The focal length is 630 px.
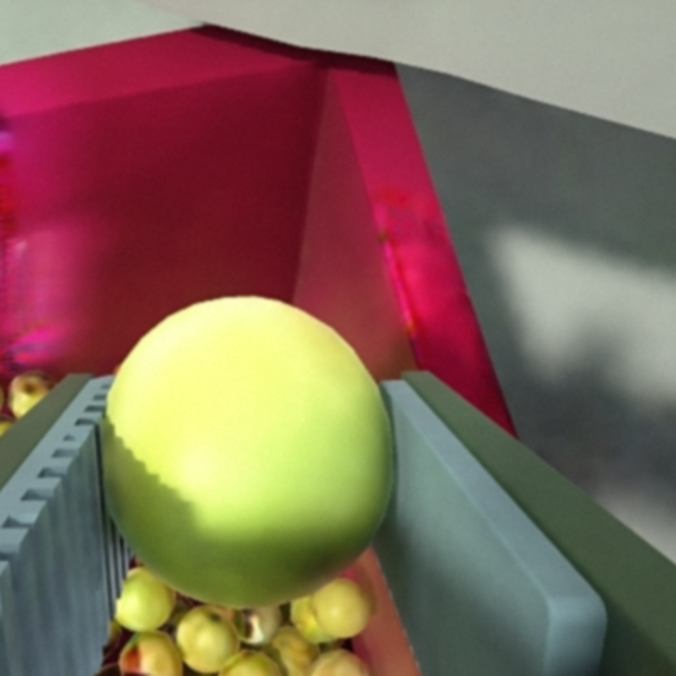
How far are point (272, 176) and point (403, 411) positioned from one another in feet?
0.63

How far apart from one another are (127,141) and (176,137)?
0.053 ft

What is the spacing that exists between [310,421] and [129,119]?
16.6 cm

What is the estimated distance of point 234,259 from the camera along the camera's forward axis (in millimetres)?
297

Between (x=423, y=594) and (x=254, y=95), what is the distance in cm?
17.6

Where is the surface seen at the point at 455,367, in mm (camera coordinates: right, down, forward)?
(29, 8, 171)

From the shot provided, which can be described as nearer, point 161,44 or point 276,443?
point 276,443

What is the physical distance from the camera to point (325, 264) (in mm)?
256

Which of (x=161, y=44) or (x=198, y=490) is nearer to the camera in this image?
(x=198, y=490)

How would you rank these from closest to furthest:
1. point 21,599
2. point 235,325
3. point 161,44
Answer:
point 21,599, point 235,325, point 161,44

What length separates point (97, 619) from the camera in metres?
0.06

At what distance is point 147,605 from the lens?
322mm

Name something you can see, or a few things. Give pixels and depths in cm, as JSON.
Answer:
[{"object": "yellow-green fruit", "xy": [271, 460], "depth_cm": 5.7}]

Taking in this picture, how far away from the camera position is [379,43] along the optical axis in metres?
0.18

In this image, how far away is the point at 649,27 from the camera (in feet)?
0.52

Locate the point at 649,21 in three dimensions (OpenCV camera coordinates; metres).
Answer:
(0.065, -0.068, 0.157)

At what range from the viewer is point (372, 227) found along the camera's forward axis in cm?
18.5

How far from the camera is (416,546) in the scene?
0.206ft
